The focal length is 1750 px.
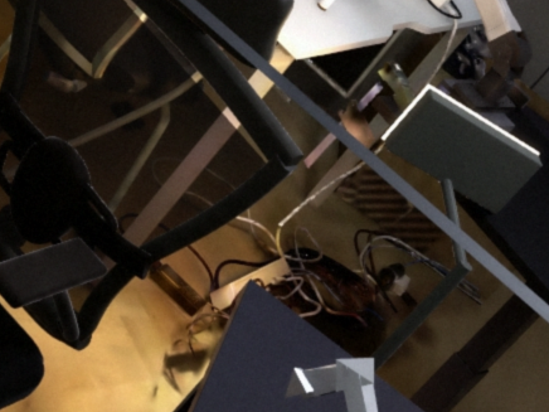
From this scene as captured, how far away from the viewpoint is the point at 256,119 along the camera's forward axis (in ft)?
8.110

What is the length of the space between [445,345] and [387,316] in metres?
0.204

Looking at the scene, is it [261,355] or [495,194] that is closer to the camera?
[261,355]

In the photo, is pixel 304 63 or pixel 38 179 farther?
pixel 304 63

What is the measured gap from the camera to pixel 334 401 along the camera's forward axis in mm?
2597

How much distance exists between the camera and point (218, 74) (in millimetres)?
2500

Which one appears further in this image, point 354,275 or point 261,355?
point 354,275

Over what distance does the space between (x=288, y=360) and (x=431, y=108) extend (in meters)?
0.451

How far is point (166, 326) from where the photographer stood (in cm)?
390.0

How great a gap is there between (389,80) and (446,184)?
0.736 m

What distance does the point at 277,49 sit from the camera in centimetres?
355.4

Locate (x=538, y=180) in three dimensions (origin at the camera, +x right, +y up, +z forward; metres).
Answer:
(0.553, 0.053, 3.685)

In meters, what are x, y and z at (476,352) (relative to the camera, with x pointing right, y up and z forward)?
(0.424, -0.307, 3.697)

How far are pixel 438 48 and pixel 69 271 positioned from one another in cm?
228.9

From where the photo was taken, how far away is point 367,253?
4808mm

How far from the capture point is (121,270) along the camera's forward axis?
265.7cm

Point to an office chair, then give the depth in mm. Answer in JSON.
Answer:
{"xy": [130, 156], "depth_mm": 2602}

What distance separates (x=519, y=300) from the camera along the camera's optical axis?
363.9cm
